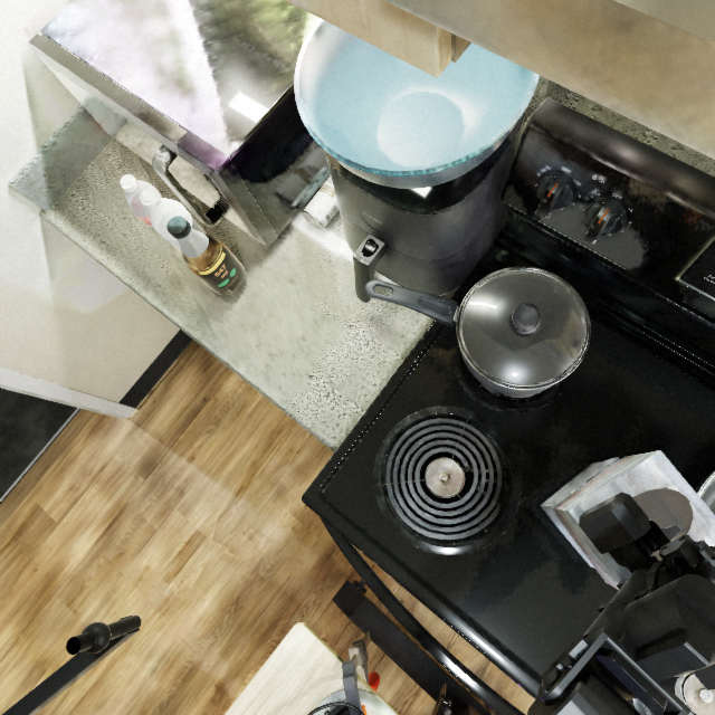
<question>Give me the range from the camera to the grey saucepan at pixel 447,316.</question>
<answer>0.856 m</answer>
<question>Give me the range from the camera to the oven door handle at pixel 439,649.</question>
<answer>0.870 m</answer>
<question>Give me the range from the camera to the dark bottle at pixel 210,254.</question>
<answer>0.960 m</answer>
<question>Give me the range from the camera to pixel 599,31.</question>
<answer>0.142 m</answer>
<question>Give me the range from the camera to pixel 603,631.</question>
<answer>0.419 m</answer>
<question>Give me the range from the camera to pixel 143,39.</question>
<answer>0.916 m</answer>
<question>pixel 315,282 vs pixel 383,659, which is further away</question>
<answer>pixel 383,659</answer>
